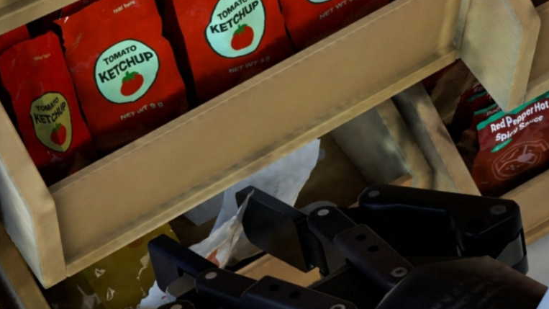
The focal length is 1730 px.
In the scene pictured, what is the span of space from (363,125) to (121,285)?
0.383 ft

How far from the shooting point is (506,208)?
22.61 inches

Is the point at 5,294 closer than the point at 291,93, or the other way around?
the point at 291,93

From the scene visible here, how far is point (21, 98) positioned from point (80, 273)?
0.491ft

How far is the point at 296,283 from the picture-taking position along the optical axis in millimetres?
693

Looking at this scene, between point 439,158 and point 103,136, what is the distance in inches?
6.21

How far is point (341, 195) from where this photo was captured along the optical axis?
72.4 cm

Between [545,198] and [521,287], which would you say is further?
[545,198]

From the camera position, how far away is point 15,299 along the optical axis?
0.64 meters

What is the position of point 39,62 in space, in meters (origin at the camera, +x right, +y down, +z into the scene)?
(-0.073, -0.029, 0.540)

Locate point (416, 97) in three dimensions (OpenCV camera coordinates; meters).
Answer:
(0.055, -0.022, 0.671)

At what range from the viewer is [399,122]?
68.0 cm

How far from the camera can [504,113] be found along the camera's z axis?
0.67 m

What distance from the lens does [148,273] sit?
68.4 centimetres

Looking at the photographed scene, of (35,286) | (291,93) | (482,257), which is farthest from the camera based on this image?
(35,286)

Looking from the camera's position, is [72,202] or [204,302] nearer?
[72,202]

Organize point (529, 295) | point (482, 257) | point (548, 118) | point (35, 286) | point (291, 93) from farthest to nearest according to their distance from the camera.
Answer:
point (548, 118) > point (35, 286) > point (291, 93) > point (482, 257) > point (529, 295)

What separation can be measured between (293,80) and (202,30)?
0.112 feet

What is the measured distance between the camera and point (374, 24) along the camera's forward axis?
22.18 inches

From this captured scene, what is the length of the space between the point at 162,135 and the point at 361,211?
9.4 centimetres

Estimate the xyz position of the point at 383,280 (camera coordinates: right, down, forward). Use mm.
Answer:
(34, 40, 546)

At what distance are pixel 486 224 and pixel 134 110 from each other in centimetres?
12.1

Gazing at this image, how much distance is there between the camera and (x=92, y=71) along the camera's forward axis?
0.56 meters
